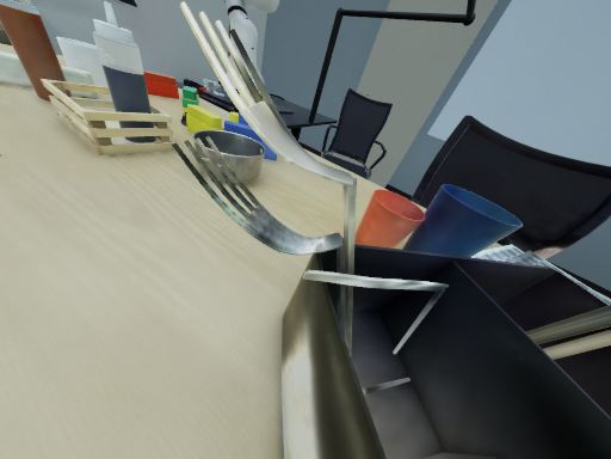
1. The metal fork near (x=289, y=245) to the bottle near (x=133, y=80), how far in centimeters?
40.4 cm
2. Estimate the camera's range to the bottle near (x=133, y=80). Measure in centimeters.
28.7 cm
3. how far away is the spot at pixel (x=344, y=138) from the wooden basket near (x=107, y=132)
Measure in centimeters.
184.8 cm
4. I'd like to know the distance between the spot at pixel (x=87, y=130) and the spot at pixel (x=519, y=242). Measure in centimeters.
103.4 cm
